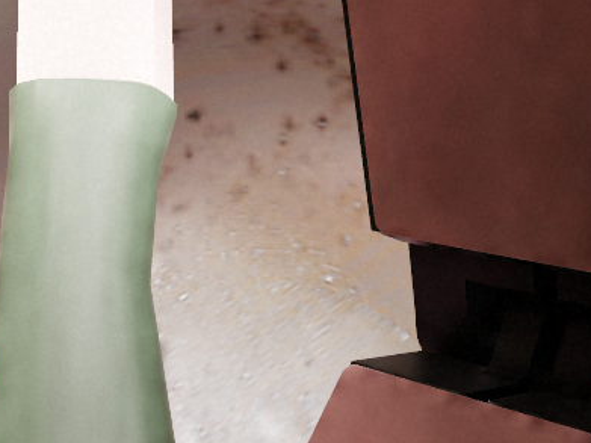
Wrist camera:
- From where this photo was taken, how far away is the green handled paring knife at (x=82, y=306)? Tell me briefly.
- The green handled paring knife at (x=82, y=306) sits 114 millimeters from the camera.
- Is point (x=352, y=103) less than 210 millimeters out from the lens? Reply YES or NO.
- NO
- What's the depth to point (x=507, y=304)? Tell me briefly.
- Relative to the camera, point (x=507, y=304) sits at a depth of 106 millimeters.
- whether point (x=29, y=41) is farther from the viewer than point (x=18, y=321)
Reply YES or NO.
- YES
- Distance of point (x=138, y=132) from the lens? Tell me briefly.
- The distance from the camera to point (x=138, y=132) is 132 millimeters.
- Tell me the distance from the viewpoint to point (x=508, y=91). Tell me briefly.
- From where the picture was taken, point (x=508, y=91) is about 86 millimeters away.
